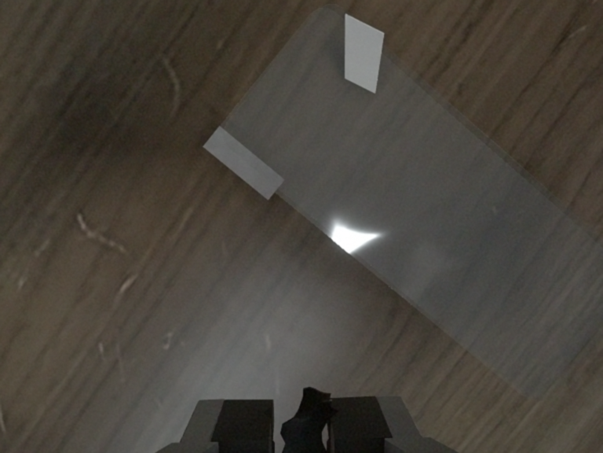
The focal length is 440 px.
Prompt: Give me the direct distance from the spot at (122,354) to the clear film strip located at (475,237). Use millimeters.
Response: Best guess: 131 mm.

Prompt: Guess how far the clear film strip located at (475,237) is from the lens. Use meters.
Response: About 0.153 m.

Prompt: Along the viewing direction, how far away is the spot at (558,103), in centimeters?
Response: It's roughly 15.5 cm from the lens.

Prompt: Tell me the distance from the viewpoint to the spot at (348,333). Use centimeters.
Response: It's roughly 15.8 cm from the lens.

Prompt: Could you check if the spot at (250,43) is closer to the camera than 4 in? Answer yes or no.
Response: No.

